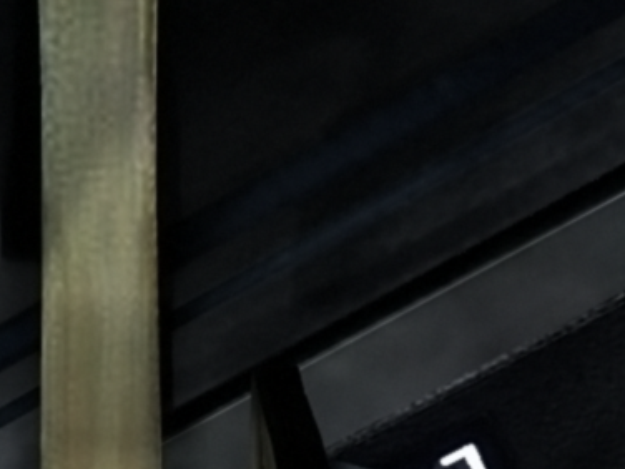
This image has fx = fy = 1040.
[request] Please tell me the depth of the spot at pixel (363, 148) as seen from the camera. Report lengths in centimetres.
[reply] Maybe 18.9 centimetres.
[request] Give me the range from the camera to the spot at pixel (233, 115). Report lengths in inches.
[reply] Maybe 7.3 inches.
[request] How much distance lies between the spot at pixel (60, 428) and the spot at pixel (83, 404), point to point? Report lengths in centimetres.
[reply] About 0.6 centimetres apart.
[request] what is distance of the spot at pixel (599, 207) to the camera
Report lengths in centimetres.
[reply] About 21.4 centimetres.
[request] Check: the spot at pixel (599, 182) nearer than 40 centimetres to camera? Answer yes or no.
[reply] yes
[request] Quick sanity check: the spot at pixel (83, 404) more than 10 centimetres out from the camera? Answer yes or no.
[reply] yes
